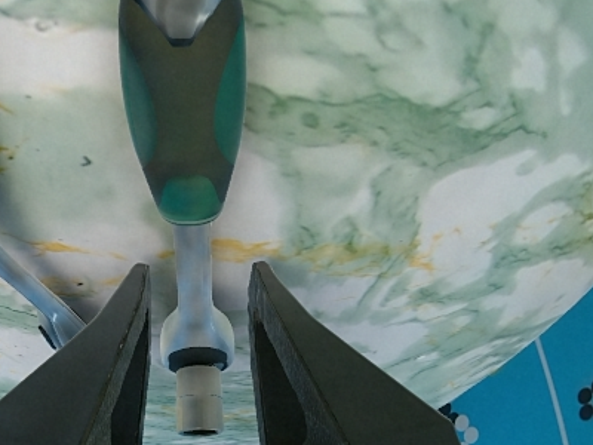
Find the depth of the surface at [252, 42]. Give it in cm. 8.5 centimeters
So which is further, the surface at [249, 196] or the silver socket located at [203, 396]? the silver socket located at [203, 396]
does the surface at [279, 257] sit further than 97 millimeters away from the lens yep
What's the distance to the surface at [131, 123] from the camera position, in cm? 7.5 centimeters
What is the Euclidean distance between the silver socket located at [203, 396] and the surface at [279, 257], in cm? 5.6 centimeters
